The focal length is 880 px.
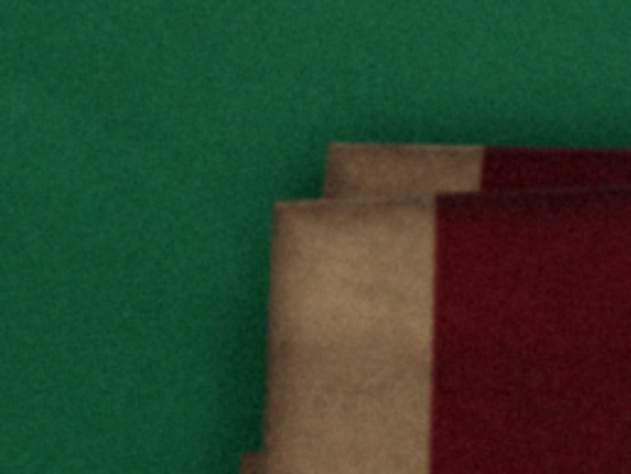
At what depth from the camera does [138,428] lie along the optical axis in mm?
157

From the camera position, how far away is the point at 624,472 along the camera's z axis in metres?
0.12

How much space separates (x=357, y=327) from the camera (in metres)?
0.13

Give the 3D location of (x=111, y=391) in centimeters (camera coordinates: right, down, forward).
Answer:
(-3.7, 2.8, 15.9)

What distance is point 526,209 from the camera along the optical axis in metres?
0.13

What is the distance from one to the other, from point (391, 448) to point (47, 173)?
8.7 centimetres

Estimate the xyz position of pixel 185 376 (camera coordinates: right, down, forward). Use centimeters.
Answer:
(-2.3, 2.5, 15.6)

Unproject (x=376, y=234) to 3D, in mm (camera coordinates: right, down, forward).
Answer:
(9, 0, 128)

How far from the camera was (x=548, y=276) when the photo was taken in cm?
12.5

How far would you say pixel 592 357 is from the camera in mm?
123

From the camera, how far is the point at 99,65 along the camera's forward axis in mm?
167

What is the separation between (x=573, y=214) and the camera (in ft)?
0.41

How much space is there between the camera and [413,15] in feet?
0.50

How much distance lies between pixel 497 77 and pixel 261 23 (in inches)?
1.68
